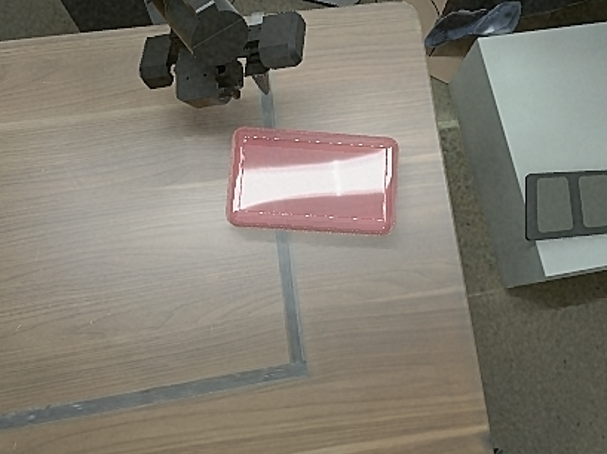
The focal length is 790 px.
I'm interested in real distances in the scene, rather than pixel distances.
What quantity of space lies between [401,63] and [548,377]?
108.4 cm

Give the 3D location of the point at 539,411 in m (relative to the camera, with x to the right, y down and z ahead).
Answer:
(0.549, 0.427, 1.832)

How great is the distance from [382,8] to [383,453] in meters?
0.572

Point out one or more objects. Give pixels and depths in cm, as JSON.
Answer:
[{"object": "translucent pink container", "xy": [340, 169], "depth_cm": 95.4}, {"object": "white box", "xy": [518, 110], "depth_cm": 161.6}]

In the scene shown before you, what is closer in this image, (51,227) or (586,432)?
(51,227)

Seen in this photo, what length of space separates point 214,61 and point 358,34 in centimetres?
36.0

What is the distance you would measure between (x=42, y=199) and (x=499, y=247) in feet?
3.746

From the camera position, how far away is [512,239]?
171.8cm

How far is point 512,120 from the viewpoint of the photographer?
161.2 cm

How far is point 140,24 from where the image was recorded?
61.74 inches

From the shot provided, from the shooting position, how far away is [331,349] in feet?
3.212

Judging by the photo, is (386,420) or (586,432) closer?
(386,420)

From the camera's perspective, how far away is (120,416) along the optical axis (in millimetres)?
962

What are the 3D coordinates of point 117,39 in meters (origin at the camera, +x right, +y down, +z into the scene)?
(-0.239, -0.244, 1.031)

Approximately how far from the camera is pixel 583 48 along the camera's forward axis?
5.383ft

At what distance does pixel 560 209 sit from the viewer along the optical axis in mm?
1566

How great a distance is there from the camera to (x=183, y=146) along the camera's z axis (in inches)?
39.86
